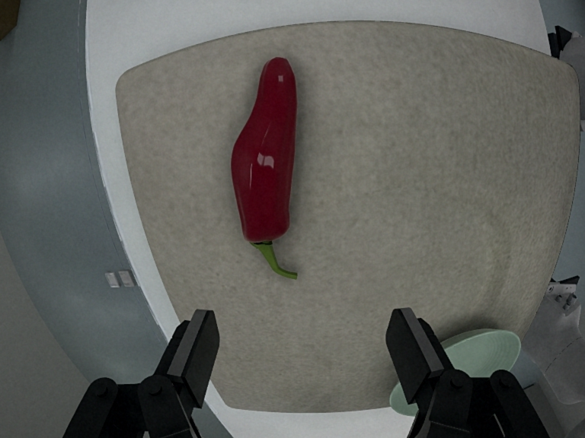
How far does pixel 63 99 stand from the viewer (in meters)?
0.930

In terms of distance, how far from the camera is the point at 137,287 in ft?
4.342

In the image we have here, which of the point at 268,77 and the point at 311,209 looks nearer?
the point at 268,77

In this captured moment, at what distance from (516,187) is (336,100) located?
0.629ft

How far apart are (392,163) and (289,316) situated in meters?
0.177

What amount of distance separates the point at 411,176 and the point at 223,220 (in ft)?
0.532

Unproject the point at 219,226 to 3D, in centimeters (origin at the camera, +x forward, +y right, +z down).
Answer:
(22.1, -6.4, 0.6)

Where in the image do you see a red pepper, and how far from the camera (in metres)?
(261, 141), 0.154 metres

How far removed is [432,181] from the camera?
189 mm

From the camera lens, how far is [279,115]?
156 millimetres

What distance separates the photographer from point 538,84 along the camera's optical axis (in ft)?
0.461

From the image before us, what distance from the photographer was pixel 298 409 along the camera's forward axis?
332 mm

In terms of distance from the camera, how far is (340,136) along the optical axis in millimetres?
184

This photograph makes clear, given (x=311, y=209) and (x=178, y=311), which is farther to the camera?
(x=178, y=311)

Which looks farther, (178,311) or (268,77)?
(178,311)

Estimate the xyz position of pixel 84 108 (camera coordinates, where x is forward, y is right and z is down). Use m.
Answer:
(0.949, -1.091, -0.580)

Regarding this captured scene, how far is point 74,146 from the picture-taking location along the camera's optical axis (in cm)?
103.0

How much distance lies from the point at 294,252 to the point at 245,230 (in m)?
0.056
